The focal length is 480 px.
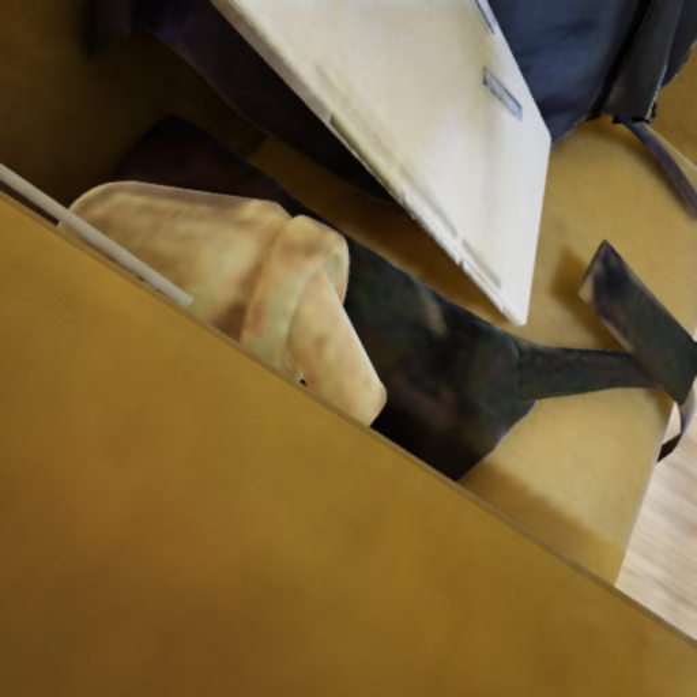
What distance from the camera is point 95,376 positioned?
9.0cm

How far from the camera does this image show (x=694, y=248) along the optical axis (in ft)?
1.572

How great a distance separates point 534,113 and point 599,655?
1.358 ft

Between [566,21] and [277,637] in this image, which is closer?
[277,637]

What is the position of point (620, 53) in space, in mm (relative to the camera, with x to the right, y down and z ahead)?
(225, -244, 399)

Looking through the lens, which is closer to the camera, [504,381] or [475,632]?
[475,632]

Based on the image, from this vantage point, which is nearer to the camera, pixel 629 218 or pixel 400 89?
pixel 400 89

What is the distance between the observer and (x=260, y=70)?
26.7cm

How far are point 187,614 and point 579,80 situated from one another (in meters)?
0.492

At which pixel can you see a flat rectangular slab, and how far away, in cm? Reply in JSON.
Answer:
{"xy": [373, 67], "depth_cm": 23.7}

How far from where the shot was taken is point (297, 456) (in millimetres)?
92

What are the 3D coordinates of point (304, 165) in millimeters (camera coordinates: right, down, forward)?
(-39, -162, 426)

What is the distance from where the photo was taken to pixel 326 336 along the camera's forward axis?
0.672 feet

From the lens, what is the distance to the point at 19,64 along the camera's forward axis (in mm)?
239

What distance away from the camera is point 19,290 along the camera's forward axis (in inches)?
3.66

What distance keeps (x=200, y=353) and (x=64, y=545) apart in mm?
40

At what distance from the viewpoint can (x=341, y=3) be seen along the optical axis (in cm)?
22.1
